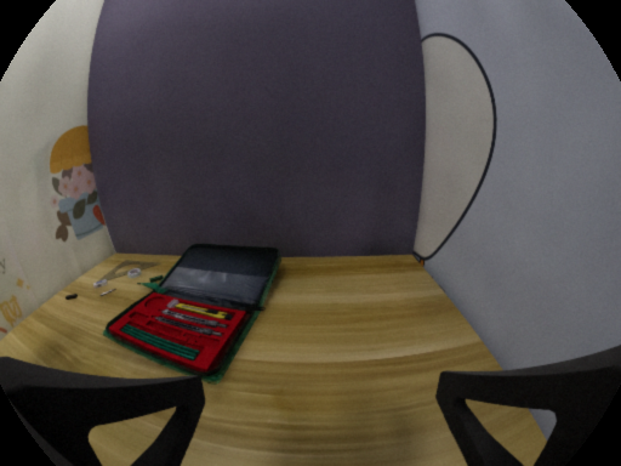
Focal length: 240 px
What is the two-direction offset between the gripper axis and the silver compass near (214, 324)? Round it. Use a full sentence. The sideways and vertical offset from the gripper's axis to the silver compass near (214, 324) is 17 cm left and 6 cm down.
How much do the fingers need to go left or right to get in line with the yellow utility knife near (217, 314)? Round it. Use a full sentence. The lateral shift required before the jaws line up with the yellow utility knife near (217, 314) is 17 cm left.
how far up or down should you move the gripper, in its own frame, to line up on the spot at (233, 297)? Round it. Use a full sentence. The up/down move of the end effector in its own frame that lines it up with the spot at (233, 297) is 3 cm down.
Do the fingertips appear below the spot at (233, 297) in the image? Yes.
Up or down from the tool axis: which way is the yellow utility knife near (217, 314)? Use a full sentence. In the end effector's frame, the vertical direction toward the yellow utility knife near (217, 314) is down.
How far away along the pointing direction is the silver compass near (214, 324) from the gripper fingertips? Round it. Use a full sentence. The fingertips would come level with the silver compass near (214, 324) after a forward move of 29 cm.
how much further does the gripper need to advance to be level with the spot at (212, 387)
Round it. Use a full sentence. The fingertips would come level with the spot at (212, 387) after a forward move of 19 cm.
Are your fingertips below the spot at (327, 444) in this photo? No.
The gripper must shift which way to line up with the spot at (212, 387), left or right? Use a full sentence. In the photo, the spot at (212, 387) is found to the left of the gripper.
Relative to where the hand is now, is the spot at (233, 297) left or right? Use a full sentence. To center on the spot at (233, 297), the arm must translate left.
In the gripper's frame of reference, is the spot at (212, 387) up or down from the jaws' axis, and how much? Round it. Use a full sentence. The gripper's vertical error to the spot at (212, 387), expressed in its own frame, is 13 cm down.
